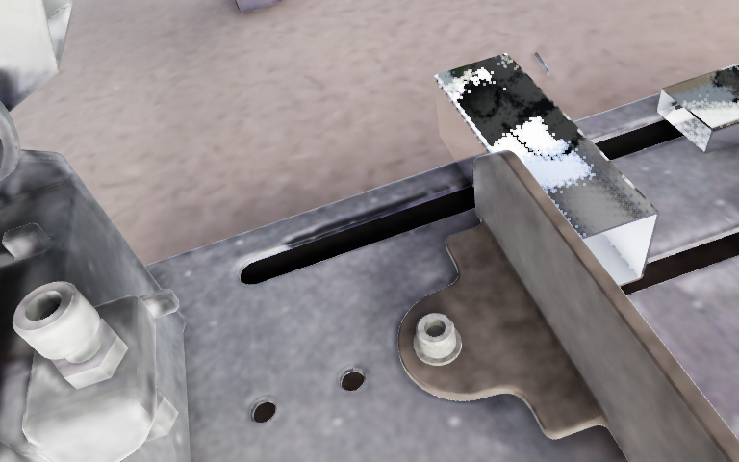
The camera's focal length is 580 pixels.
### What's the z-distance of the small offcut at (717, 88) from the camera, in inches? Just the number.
10.8

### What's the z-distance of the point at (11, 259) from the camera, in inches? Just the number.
6.5

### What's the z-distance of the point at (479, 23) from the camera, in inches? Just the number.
20.4

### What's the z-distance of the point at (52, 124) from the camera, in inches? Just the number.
20.7

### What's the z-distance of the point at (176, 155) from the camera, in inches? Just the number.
18.1

